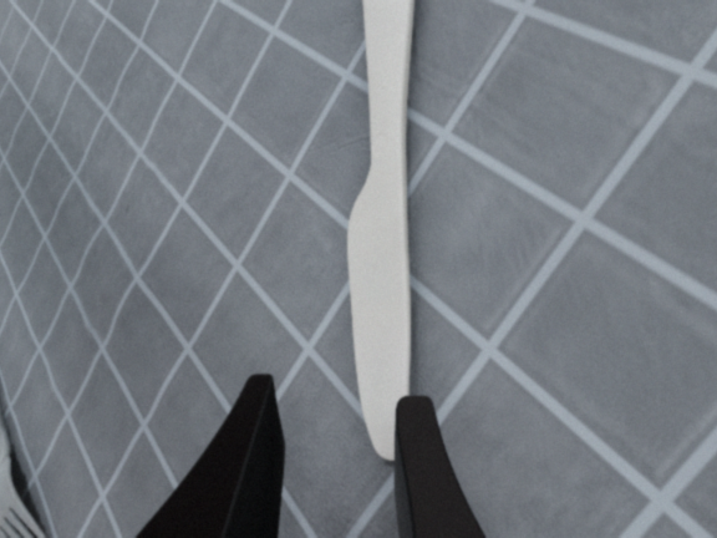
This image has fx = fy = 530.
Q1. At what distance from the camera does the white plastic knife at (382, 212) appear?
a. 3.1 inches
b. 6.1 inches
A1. b.

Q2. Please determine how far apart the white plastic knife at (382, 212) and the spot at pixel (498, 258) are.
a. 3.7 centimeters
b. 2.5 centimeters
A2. a.

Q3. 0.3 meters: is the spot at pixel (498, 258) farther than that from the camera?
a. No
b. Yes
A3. a.

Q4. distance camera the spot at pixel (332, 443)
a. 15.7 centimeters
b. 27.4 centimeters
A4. a.

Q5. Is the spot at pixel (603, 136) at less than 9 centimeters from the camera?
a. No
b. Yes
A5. a.

